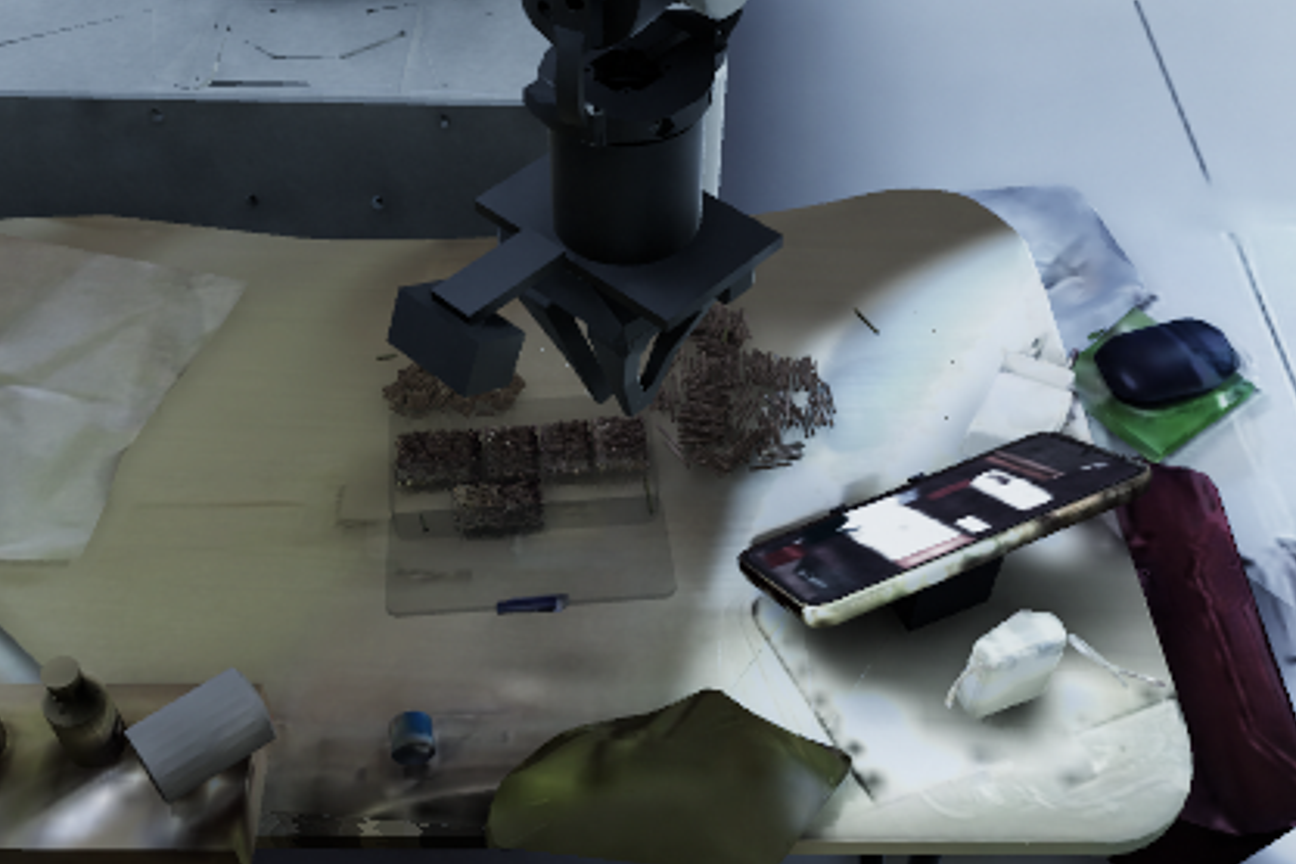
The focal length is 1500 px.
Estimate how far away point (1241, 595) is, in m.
0.804
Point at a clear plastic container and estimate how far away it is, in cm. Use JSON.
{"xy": [480, 564], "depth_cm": 63.3}
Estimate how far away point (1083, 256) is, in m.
1.116
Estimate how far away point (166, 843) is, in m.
0.555
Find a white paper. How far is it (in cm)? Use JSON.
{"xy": [13, 362], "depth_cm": 75.0}
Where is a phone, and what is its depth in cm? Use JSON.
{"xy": [989, 511], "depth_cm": 60.6}
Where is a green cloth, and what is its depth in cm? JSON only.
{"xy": [744, 822], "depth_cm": 56.4}
